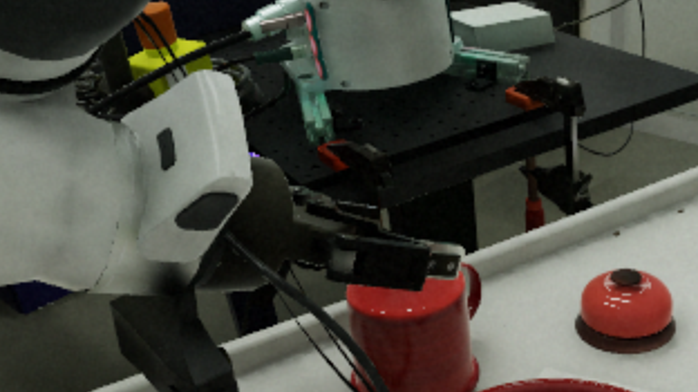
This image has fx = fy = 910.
Query: does the red desk bell near (638, 323) sit further than 100cm away from the lens
Answer yes or no.
Result: no
Query: does the spot at pixel (283, 310) sit further than 500cm away from the lens
Answer yes or no.
Result: no
Query: please estimate depth for the spot at pixel (97, 34)
Result: 39.5cm
Query: Which is closer to where the photo was taken from, the spot at pixel (10, 39) or the spot at pixel (365, 43)?
Result: the spot at pixel (10, 39)
